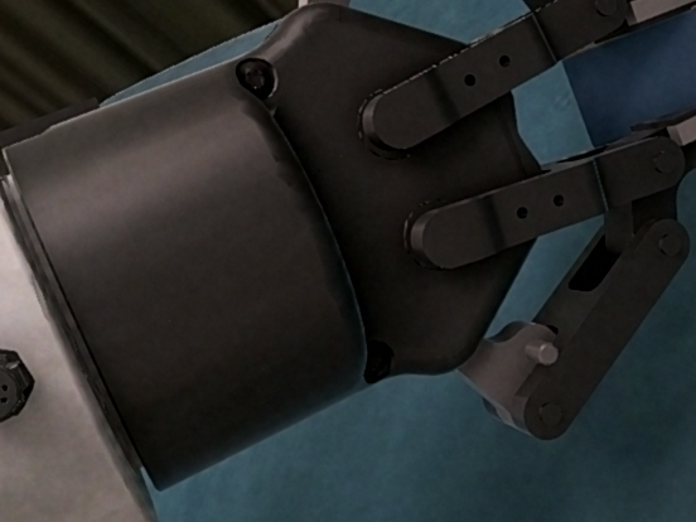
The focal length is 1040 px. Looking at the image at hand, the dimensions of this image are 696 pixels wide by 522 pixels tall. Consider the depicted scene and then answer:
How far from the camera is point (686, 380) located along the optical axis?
28.6 centimetres

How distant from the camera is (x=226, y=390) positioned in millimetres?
190

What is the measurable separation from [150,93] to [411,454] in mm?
181

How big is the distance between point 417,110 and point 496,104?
2.3 cm

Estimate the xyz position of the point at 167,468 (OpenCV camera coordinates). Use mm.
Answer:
(-33, 38, 197)

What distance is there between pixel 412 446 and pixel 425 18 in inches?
9.49

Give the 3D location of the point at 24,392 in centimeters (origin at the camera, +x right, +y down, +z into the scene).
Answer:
(-5.0, 2.0, 17.0)

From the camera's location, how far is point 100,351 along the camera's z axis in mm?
179

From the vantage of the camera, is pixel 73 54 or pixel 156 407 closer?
pixel 156 407

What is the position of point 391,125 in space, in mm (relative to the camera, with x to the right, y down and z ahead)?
(9, -27, 209)

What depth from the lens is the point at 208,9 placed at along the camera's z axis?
1.012 m

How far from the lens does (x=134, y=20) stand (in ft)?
3.251

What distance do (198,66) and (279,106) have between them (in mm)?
486

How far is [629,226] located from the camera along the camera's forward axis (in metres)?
0.239

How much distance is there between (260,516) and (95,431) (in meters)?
0.219

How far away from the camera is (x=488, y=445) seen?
0.326 meters

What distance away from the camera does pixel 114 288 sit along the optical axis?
0.590ft

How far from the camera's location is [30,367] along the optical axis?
0.170m

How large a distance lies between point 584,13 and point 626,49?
0.026 meters
